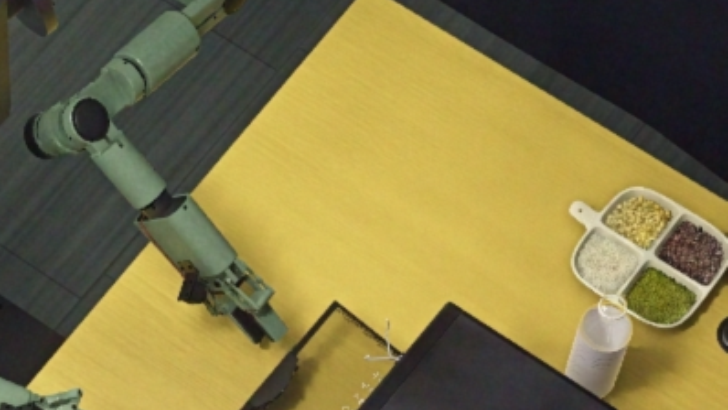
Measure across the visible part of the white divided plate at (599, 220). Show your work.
True size ≈ 19.4 cm
Edges: (570, 207), (708, 292)
Size in pixels = sqrt((708 - 570)^2 + (292 - 207)^2) = 162 px
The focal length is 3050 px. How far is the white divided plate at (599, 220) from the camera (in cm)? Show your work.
Distance = focal length * true size / size in pixels = 3050 * 19.4 / 162 = 365.2 cm
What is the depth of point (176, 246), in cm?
352.9
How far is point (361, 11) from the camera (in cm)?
384.9
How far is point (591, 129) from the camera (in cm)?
376.6
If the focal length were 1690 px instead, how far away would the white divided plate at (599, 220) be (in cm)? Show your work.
Distance = focal length * true size / size in pixels = 1690 * 19.4 / 162 = 202.4 cm
